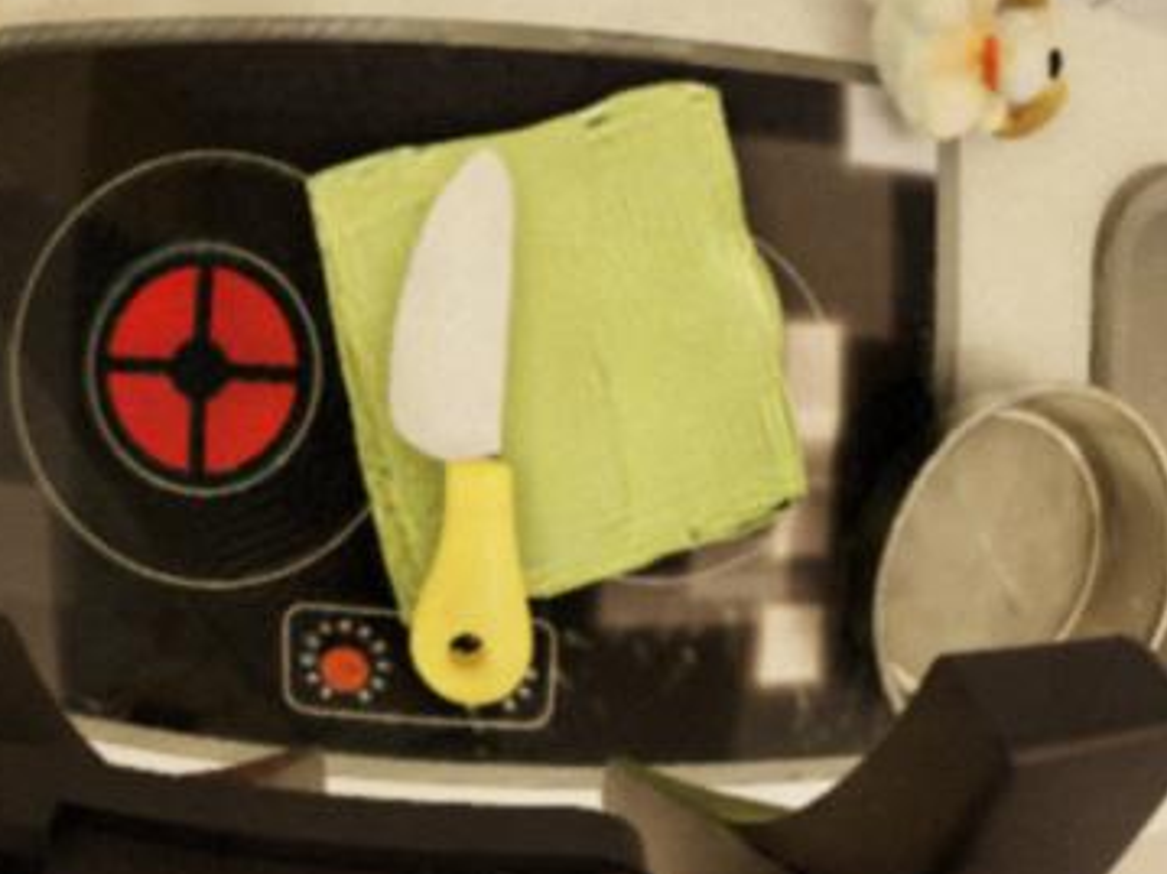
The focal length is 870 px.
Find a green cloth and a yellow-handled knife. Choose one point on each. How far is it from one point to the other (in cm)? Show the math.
Green cloth: pixel (622, 284), depth ≈ 20.0 cm
Yellow-handled knife: pixel (463, 225), depth ≈ 19.6 cm
Offset in the image plane ≈ 3.9 cm
Depth offset = 20.0 - 19.6 = 0.4 cm
Straight-line distance = √(offset in the image plane² + depth offset²) = √(3.9² + 0.4²) = 3.9 cm
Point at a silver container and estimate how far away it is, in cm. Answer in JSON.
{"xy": [957, 521], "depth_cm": 20.7}
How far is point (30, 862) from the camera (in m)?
0.038
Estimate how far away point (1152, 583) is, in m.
0.185
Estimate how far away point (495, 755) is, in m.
0.207
